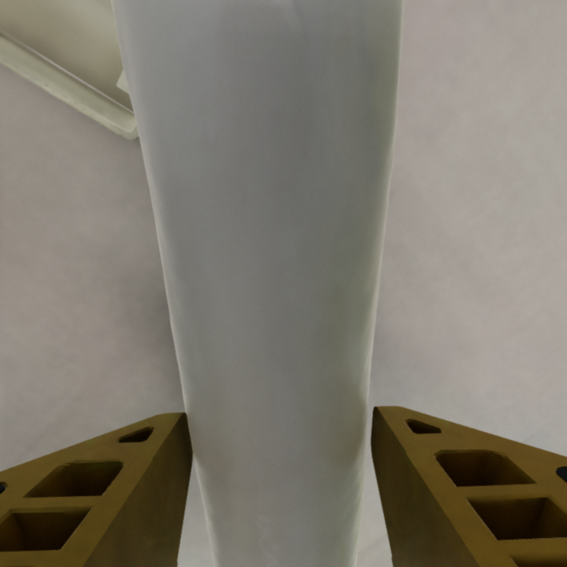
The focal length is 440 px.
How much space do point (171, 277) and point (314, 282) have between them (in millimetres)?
24

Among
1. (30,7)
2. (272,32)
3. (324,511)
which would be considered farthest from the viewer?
(30,7)

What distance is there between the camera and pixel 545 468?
65mm

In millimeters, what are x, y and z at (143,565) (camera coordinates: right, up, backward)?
(-22, -43, -68)

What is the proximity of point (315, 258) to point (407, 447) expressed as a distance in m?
0.04

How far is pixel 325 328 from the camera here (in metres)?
0.07

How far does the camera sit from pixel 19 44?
0.17 metres

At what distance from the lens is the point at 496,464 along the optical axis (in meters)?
0.07

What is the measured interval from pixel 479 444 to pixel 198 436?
0.173ft

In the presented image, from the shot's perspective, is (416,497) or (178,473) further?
(178,473)

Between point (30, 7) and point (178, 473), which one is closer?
point (178, 473)

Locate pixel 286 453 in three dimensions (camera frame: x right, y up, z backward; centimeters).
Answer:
(0.0, -3.2, -8.2)

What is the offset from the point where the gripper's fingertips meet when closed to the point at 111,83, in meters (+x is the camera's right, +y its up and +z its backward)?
(-0.068, 0.112, -0.081)

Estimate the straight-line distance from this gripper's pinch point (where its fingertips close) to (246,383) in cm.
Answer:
2.7

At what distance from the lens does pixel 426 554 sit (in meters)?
0.07

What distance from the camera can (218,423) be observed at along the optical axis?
0.08 m

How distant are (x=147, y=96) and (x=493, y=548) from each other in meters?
0.07

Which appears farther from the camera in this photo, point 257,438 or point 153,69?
point 257,438

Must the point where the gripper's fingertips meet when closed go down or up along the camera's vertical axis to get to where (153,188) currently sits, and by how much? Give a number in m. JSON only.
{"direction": "up", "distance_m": 0.046}

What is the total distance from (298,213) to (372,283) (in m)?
0.02

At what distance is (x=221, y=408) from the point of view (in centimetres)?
7.9

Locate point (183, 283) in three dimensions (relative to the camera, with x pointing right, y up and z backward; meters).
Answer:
(-0.016, 0.000, -0.070)

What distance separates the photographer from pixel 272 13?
4.8cm

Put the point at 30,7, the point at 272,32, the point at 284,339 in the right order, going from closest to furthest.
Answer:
the point at 272,32 → the point at 284,339 → the point at 30,7

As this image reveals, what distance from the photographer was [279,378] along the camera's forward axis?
0.07 metres

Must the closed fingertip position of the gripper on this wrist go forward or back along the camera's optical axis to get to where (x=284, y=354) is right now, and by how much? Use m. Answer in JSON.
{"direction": "back", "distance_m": 0.025}

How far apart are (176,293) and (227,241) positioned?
1.8cm
